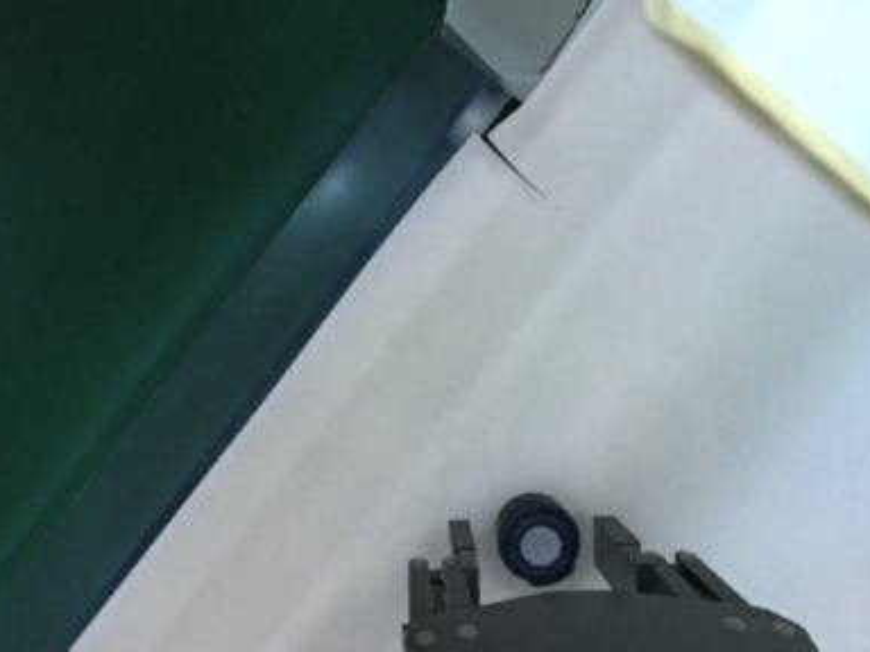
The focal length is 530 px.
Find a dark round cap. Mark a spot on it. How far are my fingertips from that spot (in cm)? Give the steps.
Where the fingertips would meet: pixel (534, 547), depth ~ 18.4 cm
Dark round cap: pixel (533, 535), depth ~ 18.4 cm
Ahead = object depth - fingertip depth = 18.4 - 18.4 = 0.0 cm
Right of the fingertips ~ 0.0 cm
Down from the fingertips ~ -0.4 cm
Distance = sqrt(ahead**2 + right**2 + down**2) = sqrt(0.0**2 + 0.0**2 + (-0.4)**2) = 0.4 cm
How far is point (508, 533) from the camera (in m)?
0.186
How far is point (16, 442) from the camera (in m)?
0.204
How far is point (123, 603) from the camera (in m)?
0.196
